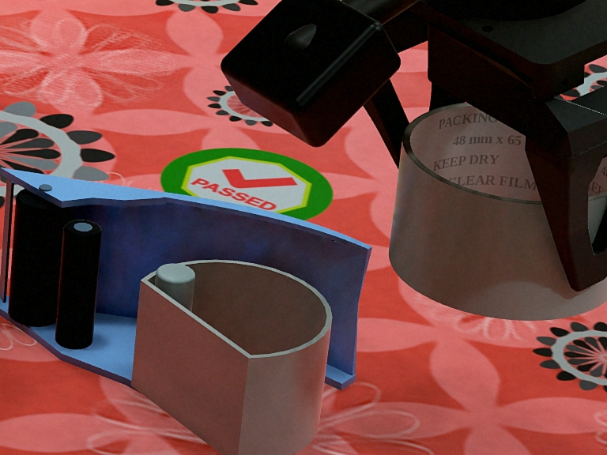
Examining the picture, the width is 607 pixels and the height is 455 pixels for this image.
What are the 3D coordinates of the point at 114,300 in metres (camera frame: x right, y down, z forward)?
(-0.073, 0.028, 1.196)

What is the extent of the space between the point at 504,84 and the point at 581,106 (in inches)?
1.05

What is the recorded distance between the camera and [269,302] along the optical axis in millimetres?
1155

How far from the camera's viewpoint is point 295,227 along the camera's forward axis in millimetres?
1163

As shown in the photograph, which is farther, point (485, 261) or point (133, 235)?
point (133, 235)

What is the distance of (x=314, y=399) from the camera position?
1.119 meters

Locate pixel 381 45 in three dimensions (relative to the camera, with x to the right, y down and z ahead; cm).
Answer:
(2.5, -5.8, 98.1)

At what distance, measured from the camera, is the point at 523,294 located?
1.060 meters

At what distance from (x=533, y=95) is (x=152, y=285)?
0.639 feet

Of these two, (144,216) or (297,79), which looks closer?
(297,79)

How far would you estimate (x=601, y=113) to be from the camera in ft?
3.291

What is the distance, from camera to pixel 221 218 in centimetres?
117.4

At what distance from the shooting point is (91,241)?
1.151 m

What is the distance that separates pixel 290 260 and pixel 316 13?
0.200 metres

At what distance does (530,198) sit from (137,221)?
0.509 ft

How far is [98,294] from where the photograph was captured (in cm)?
119.5

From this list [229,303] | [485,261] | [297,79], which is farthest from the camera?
[229,303]

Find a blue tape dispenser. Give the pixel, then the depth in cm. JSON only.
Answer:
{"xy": [197, 312], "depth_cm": 115.8}
